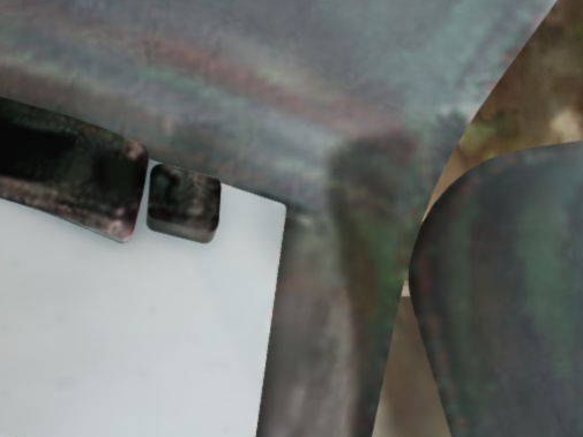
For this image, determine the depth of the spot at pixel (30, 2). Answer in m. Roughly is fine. 0.51 m
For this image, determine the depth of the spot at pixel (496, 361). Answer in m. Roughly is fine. 0.55 m
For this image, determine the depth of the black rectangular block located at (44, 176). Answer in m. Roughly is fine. 0.49 m
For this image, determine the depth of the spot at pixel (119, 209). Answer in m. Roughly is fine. 0.48 m
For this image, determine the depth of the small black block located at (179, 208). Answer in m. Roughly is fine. 0.48 m
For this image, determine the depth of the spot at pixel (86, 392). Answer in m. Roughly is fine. 0.46 m
